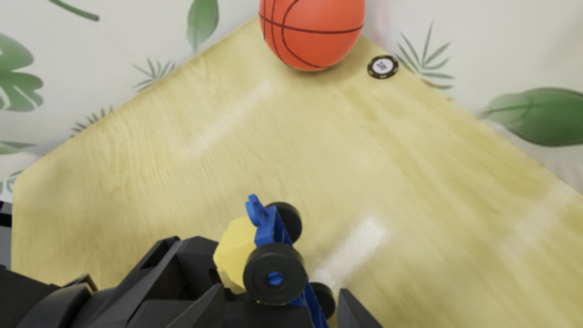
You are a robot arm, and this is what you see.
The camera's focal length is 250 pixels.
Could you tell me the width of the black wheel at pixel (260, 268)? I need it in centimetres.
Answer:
roughly 2.6 centimetres
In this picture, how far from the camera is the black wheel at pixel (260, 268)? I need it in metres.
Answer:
roughly 0.108 metres
